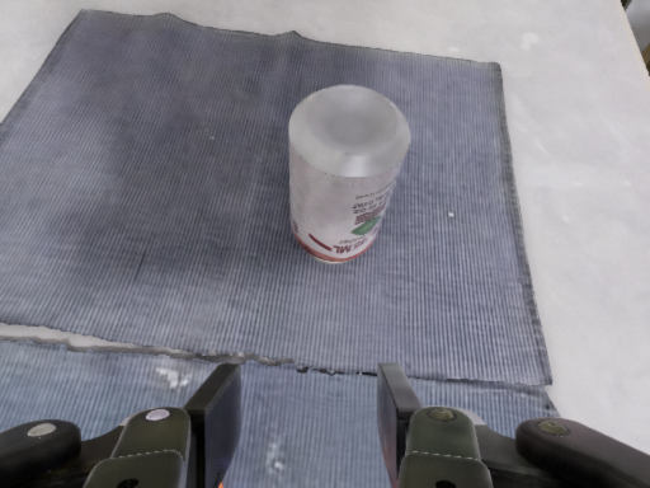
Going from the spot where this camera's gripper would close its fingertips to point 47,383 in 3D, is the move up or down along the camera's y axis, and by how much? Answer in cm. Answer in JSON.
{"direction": "down", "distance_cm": 4.0}

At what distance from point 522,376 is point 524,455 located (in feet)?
0.774

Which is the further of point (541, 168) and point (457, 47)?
point (457, 47)

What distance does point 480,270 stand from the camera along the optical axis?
316mm

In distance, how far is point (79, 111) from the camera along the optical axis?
0.365m

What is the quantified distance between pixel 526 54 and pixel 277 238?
1.153 feet

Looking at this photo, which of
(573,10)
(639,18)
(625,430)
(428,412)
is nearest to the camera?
(428,412)

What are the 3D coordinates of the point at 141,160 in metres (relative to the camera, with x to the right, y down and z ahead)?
(-0.153, -0.069, 0.344)

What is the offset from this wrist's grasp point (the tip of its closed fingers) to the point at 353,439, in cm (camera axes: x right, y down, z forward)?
(2.2, 7.4, 12.8)

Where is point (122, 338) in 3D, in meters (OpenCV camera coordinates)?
(-0.135, 0.063, 0.274)

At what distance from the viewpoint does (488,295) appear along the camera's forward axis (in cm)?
30.6

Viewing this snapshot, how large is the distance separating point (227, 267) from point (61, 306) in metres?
0.114

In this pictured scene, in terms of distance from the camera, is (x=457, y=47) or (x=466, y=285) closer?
(x=466, y=285)

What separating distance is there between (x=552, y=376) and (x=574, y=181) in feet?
0.598

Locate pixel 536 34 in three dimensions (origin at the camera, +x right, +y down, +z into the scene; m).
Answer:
(0.239, -0.236, 0.465)

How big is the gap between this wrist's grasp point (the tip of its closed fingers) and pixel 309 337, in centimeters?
15.8

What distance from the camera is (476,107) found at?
0.400 meters

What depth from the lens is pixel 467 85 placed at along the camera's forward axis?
41.4 cm

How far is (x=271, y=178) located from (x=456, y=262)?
0.538ft

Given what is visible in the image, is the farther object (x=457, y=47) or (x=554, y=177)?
(x=457, y=47)

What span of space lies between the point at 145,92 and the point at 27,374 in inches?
9.99

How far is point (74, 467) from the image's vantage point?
0.071 metres

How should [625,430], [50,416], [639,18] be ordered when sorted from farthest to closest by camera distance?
1. [639,18]
2. [625,430]
3. [50,416]

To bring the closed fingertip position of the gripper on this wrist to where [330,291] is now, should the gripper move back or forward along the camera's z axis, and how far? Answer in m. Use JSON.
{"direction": "forward", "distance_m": 0.174}

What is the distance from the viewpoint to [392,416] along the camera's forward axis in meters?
0.093

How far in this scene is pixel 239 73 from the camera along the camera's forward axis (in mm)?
401

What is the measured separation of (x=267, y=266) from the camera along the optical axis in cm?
30.6
